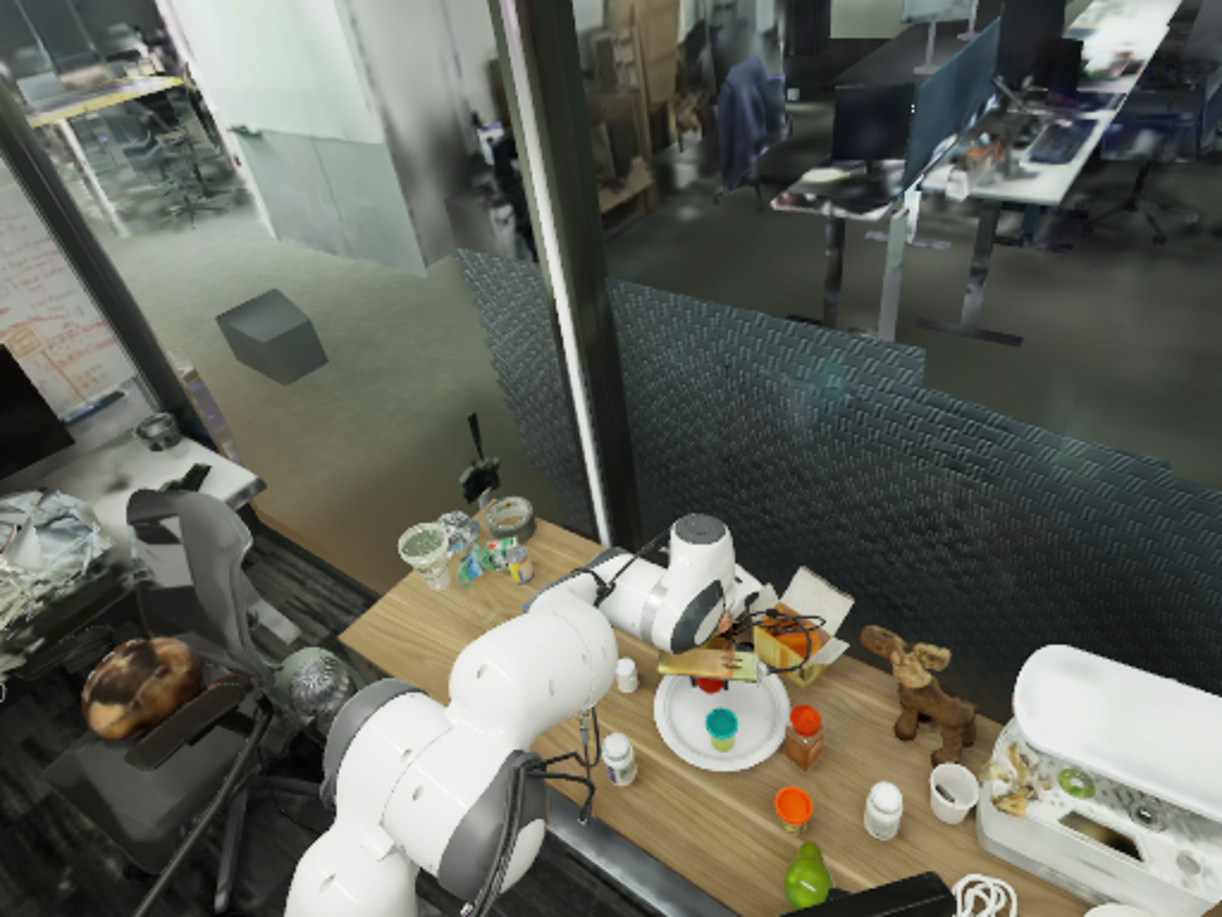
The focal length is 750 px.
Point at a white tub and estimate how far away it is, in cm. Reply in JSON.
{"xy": [963, 779], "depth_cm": 104.9}
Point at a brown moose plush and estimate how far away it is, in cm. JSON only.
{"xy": [920, 705], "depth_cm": 108.8}
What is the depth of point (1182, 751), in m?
0.781
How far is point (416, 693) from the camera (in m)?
0.688
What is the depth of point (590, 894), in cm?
202.9
